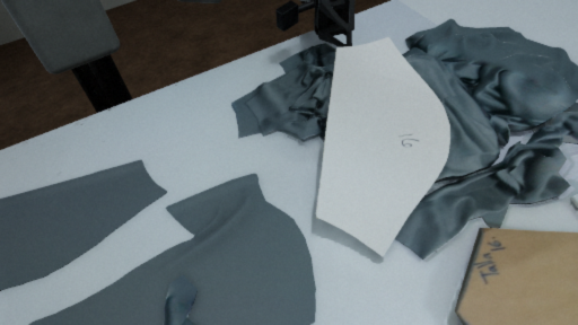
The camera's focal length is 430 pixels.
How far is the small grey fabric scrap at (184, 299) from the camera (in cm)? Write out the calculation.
Actual span ≈ 3.9 cm
Edges: (166, 299), (195, 299)
Span in pixels = 195 − 166 = 29 px
Distance = focal length × actual span ÷ span in pixels = 430 × 3.9 ÷ 29 = 57.8 cm
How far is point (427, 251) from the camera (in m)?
0.572
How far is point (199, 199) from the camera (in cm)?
68.6
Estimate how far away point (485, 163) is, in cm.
63.6
